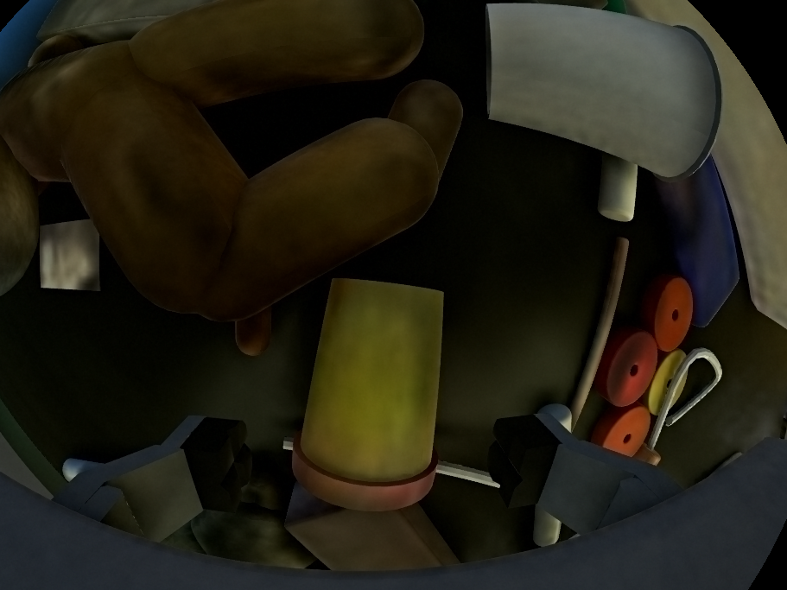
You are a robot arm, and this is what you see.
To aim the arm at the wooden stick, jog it 10.1 cm to the right and 5.0 cm up.
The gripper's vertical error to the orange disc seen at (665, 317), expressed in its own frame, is 2.9 cm up.
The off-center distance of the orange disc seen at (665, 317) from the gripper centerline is 13.4 cm to the right.
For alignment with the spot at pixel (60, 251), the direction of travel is left.
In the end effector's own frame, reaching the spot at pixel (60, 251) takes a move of 14.1 cm to the left, 5.8 cm up and 3.8 cm forward.
